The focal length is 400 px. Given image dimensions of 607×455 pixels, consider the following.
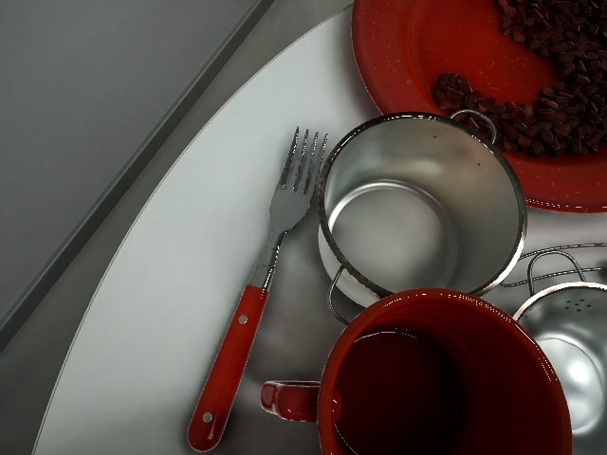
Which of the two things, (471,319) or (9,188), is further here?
(9,188)

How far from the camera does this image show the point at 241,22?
490mm

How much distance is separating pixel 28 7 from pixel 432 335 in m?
0.320

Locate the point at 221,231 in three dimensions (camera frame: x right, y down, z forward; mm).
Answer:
(-51, 3, 249)

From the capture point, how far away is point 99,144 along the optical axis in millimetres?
376

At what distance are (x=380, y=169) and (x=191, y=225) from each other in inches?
4.82

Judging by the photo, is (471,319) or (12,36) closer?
(471,319)

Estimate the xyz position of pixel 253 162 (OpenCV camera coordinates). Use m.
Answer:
(-0.033, -0.043, 0.264)

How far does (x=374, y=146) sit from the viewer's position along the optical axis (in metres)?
0.219

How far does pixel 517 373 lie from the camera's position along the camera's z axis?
0.540 ft

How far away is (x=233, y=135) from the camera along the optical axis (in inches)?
10.65

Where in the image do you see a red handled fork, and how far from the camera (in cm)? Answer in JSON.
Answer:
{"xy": [207, 432], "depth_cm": 20.2}

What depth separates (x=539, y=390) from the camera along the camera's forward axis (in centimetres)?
15.3

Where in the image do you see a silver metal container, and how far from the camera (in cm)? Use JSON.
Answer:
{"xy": [473, 219], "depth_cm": 22.9}

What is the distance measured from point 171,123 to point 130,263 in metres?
0.259

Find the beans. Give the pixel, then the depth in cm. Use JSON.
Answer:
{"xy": [552, 92], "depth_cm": 27.9}

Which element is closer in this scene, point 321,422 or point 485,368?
point 321,422

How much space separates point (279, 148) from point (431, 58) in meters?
0.131

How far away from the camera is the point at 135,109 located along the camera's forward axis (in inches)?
15.66

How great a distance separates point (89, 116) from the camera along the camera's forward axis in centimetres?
34.8
